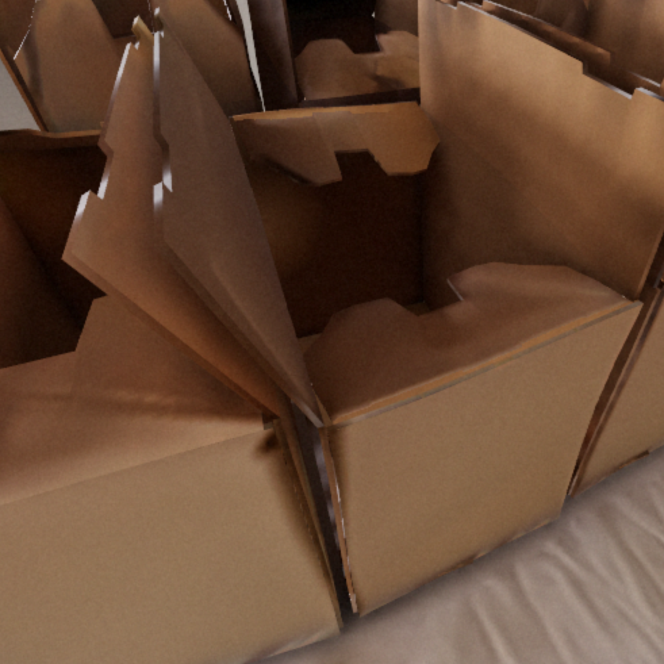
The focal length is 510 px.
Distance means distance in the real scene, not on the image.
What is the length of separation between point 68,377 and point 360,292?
0.763ft

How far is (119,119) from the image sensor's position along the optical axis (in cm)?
13.7

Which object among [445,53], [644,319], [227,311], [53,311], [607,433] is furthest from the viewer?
[53,311]

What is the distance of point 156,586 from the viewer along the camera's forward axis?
0.495 ft

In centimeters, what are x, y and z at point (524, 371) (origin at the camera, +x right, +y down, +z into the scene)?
(5.6, 1.2, 13.6)

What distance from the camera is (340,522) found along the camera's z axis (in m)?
0.155

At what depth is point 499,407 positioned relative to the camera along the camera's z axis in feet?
0.479

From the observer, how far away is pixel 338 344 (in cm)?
15.0

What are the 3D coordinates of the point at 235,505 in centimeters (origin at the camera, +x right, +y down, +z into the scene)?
(-2.3, 4.5, 13.3)

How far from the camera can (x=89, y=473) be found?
0.377ft

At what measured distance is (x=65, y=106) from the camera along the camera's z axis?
26.8cm

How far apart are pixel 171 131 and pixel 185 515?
9.3 cm

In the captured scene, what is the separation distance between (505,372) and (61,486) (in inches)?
4.16

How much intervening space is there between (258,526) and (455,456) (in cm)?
6.2

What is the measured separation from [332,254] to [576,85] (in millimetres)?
194

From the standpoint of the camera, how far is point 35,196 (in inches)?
10.57

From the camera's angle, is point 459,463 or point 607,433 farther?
point 607,433

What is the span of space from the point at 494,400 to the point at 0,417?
0.394 feet

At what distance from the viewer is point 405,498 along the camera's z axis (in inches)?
6.29

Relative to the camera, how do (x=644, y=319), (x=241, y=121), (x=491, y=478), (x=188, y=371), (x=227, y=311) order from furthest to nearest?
(x=241, y=121) → (x=491, y=478) → (x=644, y=319) → (x=188, y=371) → (x=227, y=311)

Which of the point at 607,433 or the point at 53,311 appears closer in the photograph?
the point at 607,433

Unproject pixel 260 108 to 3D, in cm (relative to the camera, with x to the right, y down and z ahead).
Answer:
(-3.4, -11.8, 29.2)

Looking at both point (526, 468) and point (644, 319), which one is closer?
point (644, 319)
